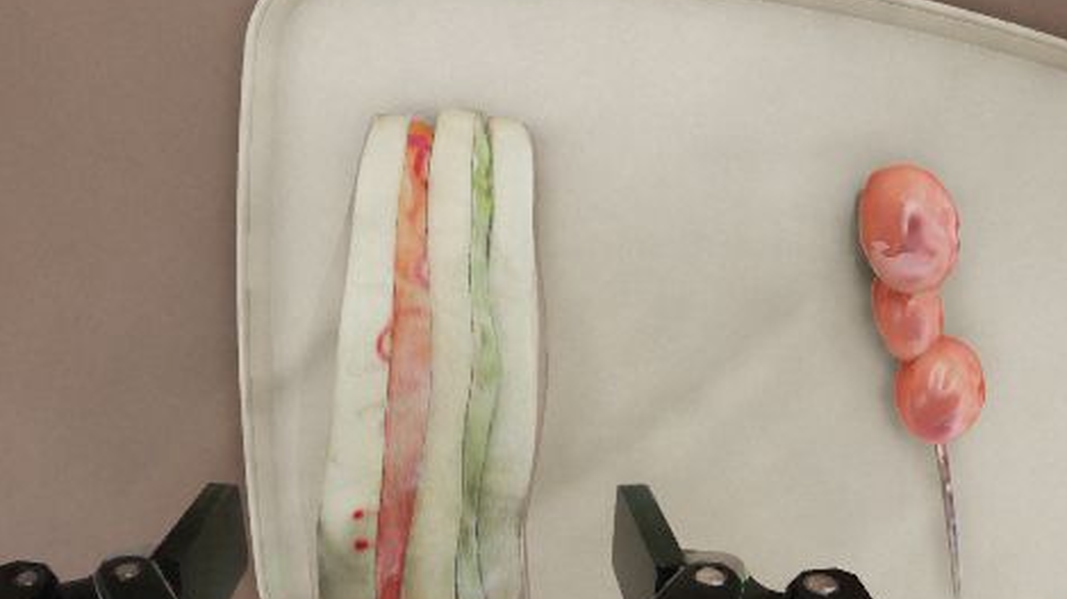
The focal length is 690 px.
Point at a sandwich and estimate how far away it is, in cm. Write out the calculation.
Pixel: (437, 333)
Edge pixels: (303, 381), (545, 397)
Span in the image = sqrt((545 - 303)**2 + (397 - 381)**2) = 243 px
True span ~ 5.7 cm
Depth = focal length * true span / span in the image = 690 * 5.7 / 243 = 16.2 cm
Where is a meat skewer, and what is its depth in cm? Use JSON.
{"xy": [947, 379], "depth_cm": 18.6}
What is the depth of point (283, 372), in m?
0.235
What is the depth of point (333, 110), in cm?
21.3
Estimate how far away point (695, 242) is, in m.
0.211
